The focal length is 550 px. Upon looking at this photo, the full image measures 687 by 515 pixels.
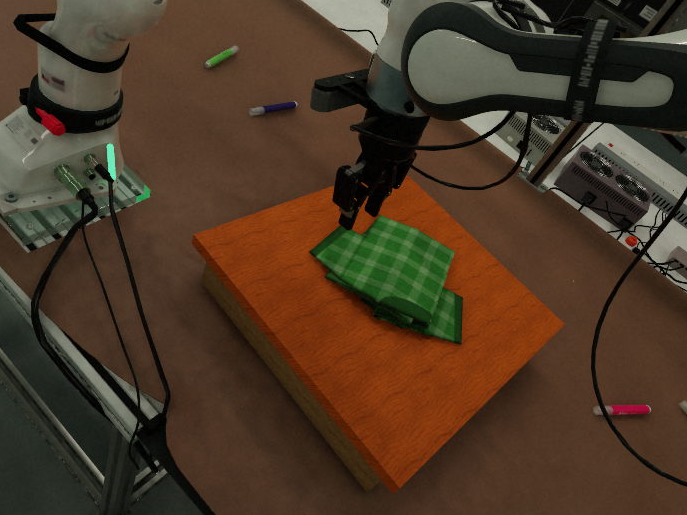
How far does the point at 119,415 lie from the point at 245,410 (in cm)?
16.3

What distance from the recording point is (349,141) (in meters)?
1.289

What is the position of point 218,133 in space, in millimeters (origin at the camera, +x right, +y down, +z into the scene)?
(-261, -258, 1130)

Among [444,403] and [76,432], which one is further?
[76,432]

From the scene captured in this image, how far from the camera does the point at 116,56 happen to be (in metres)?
0.735

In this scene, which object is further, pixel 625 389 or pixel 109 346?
pixel 625 389

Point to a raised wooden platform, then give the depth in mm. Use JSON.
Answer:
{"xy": [362, 371], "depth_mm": 744}

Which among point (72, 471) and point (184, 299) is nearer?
point (184, 299)

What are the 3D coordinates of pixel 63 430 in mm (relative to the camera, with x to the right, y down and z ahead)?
(-611, 377, 1182)

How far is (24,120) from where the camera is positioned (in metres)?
0.780

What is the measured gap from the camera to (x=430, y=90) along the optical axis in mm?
480

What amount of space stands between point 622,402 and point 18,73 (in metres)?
1.310

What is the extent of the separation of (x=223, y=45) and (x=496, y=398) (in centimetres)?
104.9

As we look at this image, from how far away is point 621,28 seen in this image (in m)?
0.407

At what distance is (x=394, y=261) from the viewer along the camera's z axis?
0.876 metres

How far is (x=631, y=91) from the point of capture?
1.348 feet

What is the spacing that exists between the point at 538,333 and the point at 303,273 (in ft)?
1.374

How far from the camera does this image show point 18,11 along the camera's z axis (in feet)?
3.783
